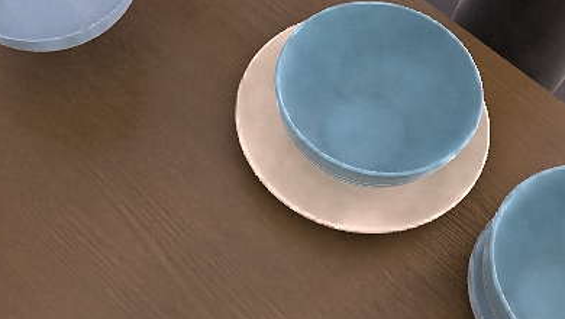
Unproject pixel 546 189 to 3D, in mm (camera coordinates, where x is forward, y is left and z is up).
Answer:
(470, -176, -20)

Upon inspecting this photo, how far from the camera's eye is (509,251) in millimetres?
485

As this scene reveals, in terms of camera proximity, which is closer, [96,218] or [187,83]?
[96,218]

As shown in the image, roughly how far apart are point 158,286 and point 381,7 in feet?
0.840

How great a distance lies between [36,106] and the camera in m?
0.529

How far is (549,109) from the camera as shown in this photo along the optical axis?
566mm

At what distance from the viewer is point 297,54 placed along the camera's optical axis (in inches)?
19.89

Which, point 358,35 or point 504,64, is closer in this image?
point 358,35

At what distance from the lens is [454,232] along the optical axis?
0.509m

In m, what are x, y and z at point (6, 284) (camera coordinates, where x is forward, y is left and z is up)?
(0.462, 0.191, -0.087)

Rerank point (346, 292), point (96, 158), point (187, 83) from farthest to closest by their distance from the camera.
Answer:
point (187, 83), point (96, 158), point (346, 292)

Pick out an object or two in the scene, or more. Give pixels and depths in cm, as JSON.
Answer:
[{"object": "blue bowl", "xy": [346, 70], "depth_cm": 54.1}]

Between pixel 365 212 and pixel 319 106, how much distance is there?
91 mm

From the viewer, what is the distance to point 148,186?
0.505 meters

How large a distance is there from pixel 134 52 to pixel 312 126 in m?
0.161

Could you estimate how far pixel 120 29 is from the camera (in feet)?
1.870

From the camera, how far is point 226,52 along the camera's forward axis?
567 millimetres

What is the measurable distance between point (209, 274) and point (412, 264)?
0.474 feet
